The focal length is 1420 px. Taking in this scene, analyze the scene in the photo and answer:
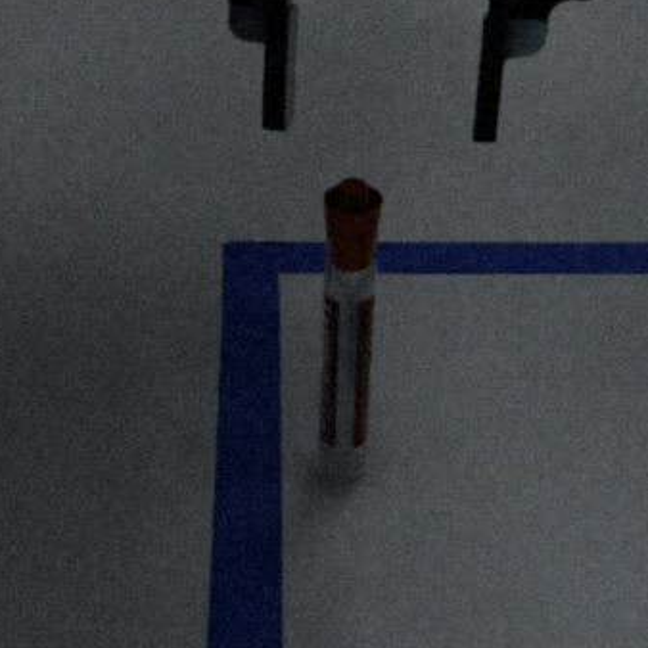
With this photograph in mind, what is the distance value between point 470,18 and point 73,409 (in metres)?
0.383

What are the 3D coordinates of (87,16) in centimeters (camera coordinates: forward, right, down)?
(80.1, -13.5, -17.5)

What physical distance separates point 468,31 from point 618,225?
198 mm

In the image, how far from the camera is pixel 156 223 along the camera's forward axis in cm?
63.7

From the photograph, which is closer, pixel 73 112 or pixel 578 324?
pixel 578 324

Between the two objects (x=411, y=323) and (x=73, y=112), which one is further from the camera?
(x=73, y=112)

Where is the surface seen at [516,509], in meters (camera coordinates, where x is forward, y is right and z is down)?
(0.501, 0.067, 0.064)

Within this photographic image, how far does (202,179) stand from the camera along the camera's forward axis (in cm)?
66.7

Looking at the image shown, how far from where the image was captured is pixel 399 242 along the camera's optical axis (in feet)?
2.061

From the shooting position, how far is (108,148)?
0.687 m

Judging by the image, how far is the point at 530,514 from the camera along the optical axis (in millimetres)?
499

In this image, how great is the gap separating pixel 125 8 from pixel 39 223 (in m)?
0.222

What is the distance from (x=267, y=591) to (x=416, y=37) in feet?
1.341

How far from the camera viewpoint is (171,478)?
508 mm

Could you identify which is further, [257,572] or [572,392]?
[572,392]

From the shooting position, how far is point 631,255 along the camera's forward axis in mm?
624

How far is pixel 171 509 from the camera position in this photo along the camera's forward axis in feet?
1.629
